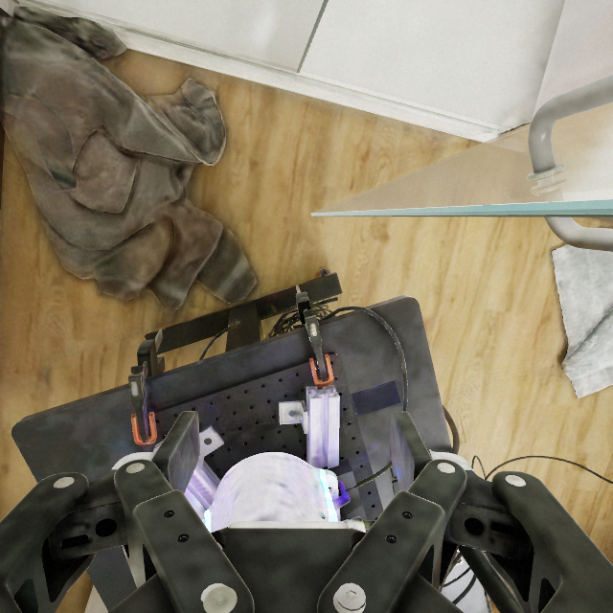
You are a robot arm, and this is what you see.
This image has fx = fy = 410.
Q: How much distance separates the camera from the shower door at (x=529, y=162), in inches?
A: The shower door at (x=529, y=162) sits about 20 inches away.
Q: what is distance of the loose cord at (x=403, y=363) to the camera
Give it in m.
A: Estimated at 0.57 metres.
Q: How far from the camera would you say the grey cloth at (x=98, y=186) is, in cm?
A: Around 109 centimetres.
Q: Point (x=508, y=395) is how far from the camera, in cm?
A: Close to 154 centimetres.
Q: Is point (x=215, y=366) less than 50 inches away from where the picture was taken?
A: yes
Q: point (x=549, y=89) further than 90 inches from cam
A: no
